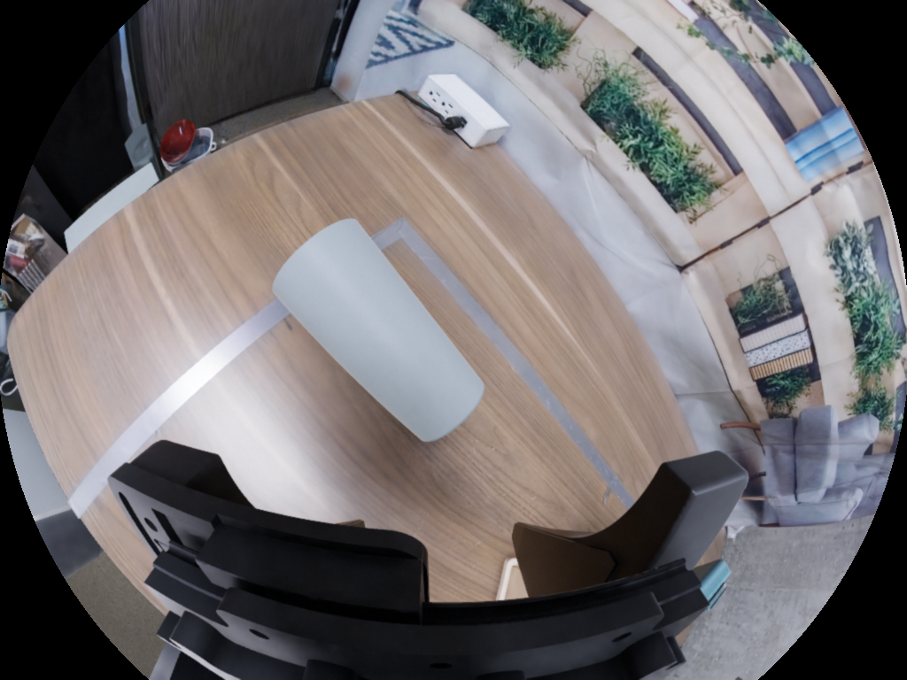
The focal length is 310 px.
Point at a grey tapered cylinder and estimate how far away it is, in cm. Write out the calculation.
Location: (429, 399)
Edge pixels: (341, 365), (421, 303)
Size in the image = sqrt((421 - 341)^2 + (365 - 303)^2) = 101 px
Actual size: about 7.6 cm
Distance = focal length * actual size / size in the image = 310 * 7.6 / 101 = 23.3 cm
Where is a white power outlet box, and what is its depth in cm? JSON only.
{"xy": [474, 128], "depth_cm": 39.0}
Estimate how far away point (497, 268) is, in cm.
37.6
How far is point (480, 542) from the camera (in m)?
0.278
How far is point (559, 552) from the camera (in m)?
0.083
